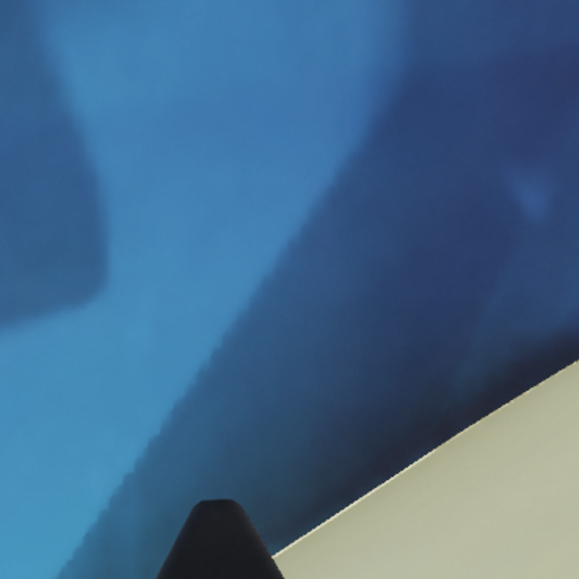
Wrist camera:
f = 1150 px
- So which is further, pixel <520, 436> or pixel <206, 510>?
- pixel <520, 436>
- Please determine whether pixel <410, 571> is closer to the camera than pixel <426, 471>. Reply YES or NO.
- YES
- Please estimate how far pixel <410, 571> lies from pixel <360, 521>. (Unit: cm)
- 2.2 cm
- For this image, determine the depth of pixel <283, 553>. (Unit: cm)
- 18.5 cm
- Need depth of pixel <360, 521> from the camera. (Unit: cm)
- 18.6 cm
- Please give distance of pixel <528, 534> from pixel <520, 436>. (Unit: cm)
- 3.4 cm
- Give me the depth of pixel <528, 534>. (Unit: cm)
- 16.3 cm
